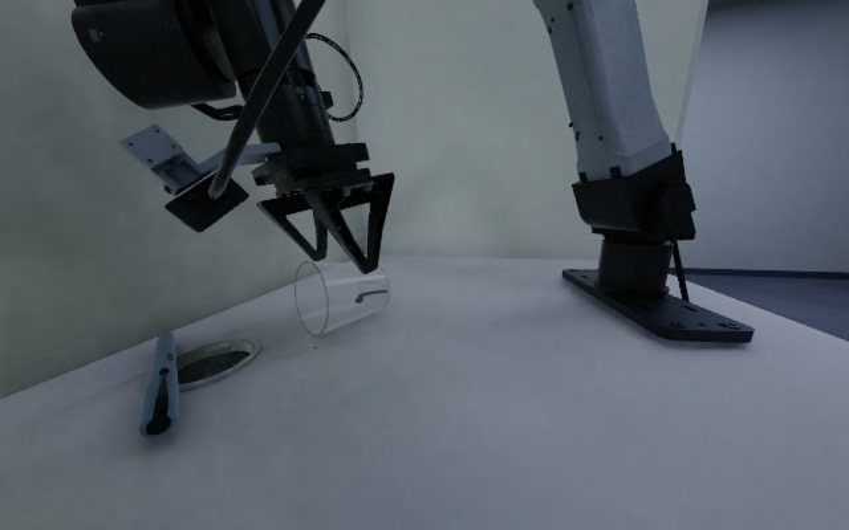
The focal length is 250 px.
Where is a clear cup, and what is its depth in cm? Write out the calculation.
Location: (319, 297)
Edge pixels: (294, 298), (389, 298)
Size in pixels = 389 - 294 = 95 px
Actual size ≈ 9.8 cm
Distance = focal length · actual size / size in pixels = 250 · 9.8 / 95 = 25.8 cm
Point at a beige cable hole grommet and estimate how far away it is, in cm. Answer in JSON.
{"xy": [216, 346], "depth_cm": 22.2}
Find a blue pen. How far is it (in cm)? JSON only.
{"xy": [161, 357], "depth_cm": 17.9}
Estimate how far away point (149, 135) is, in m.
0.132
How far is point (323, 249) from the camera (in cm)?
28.3
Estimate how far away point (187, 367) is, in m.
0.209
